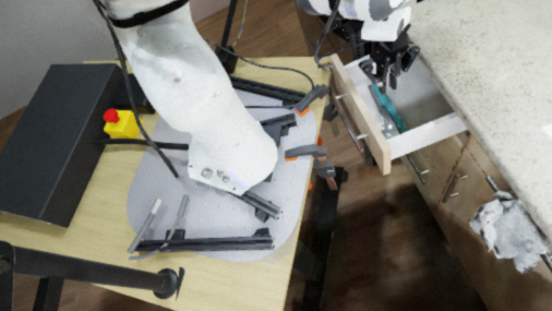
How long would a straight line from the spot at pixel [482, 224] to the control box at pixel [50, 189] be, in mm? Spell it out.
Nine hundred eighty-five millimetres

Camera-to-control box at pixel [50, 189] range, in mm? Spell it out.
Eight hundred ten millimetres

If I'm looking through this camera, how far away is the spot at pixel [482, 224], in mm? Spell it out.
Six hundred thirty-eight millimetres

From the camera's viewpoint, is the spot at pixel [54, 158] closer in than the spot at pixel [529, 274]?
No

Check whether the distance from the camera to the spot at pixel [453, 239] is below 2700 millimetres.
Yes

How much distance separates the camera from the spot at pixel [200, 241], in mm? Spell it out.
Seven hundred millimetres

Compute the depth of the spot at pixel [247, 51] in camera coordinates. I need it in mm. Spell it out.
Two thousand one hundred twenty-nine millimetres

